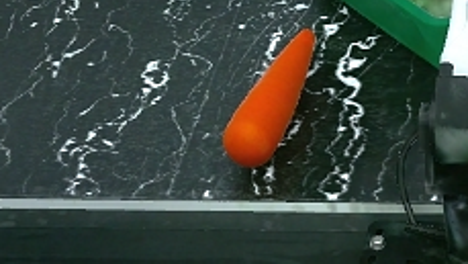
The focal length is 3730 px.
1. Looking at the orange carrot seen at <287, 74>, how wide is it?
About 4 cm across.
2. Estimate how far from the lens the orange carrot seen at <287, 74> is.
Its depth is about 314 cm.
